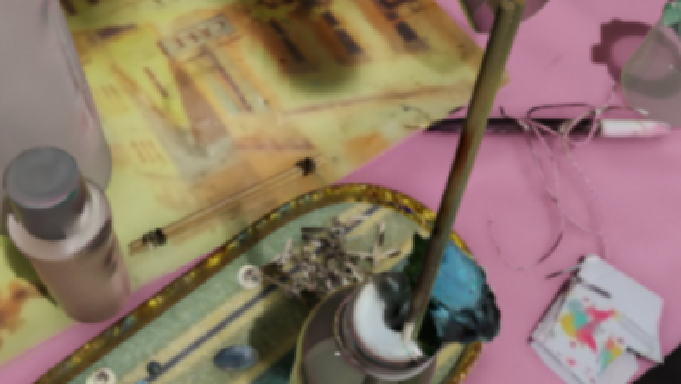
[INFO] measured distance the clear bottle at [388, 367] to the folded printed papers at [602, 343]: 16.9 centimeters
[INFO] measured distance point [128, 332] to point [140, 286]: 2.6 centimeters
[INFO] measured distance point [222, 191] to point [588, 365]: 19.1 centimeters
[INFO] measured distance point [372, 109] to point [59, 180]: 18.9 centimeters
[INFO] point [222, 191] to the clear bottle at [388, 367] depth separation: 14.6 centimeters
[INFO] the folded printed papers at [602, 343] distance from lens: 32.6 centimeters
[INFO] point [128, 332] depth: 29.6 centimeters
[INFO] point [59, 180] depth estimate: 23.0 centimeters
